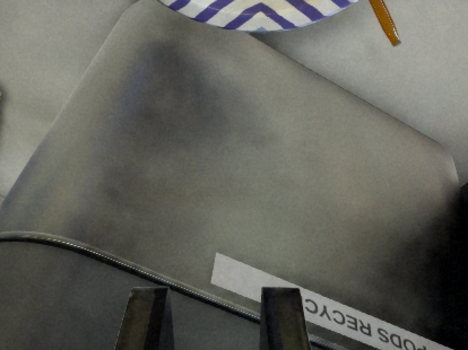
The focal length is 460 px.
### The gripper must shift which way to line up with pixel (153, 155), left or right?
left

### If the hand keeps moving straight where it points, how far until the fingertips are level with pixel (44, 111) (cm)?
about 24.0 centimeters

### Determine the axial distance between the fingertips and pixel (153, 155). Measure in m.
about 0.086 meters

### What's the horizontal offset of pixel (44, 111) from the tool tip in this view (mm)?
left by 127 millimeters

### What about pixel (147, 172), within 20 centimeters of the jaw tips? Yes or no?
yes

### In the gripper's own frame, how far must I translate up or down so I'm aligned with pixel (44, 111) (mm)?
down by 43 millimeters

